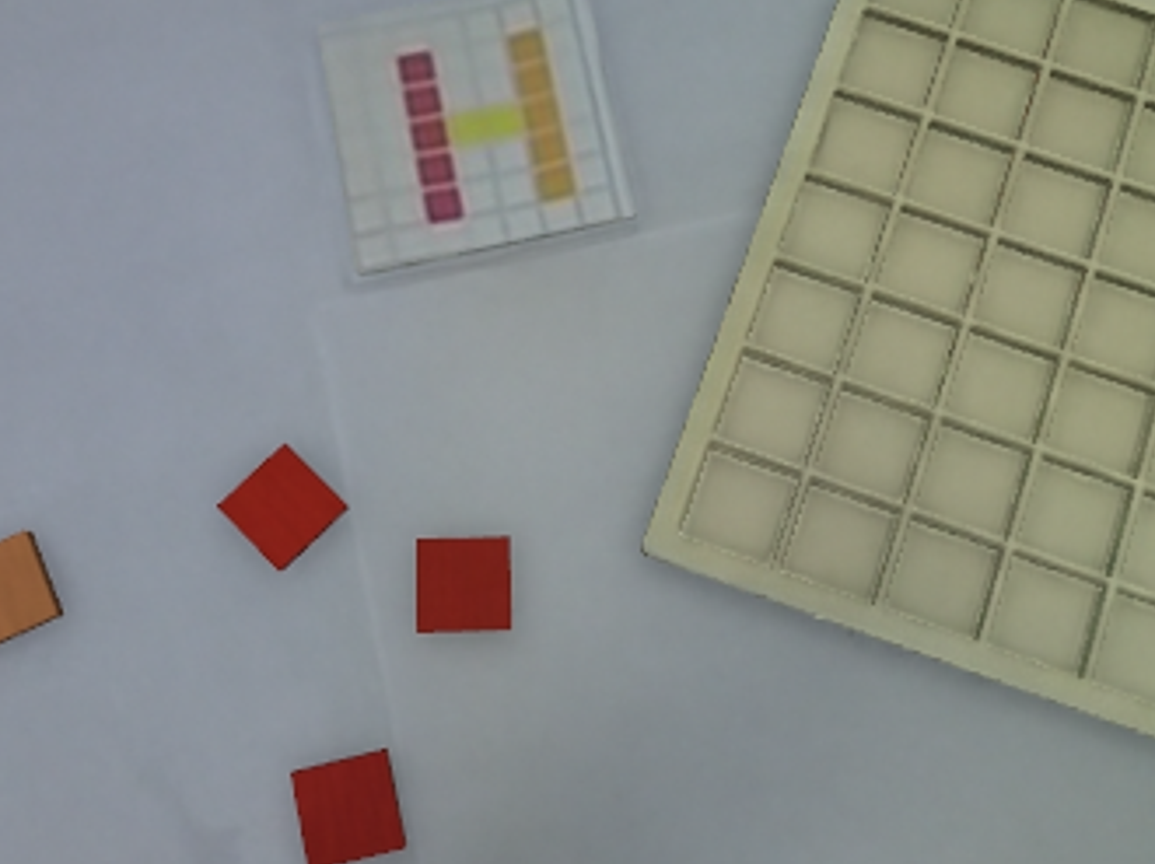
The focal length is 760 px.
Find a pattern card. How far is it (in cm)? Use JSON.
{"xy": [526, 134], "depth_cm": 22.8}
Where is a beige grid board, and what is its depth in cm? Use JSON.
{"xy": [943, 404], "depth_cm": 21.4}
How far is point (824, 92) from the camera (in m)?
0.23
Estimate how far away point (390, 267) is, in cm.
22.2
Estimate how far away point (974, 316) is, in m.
0.22
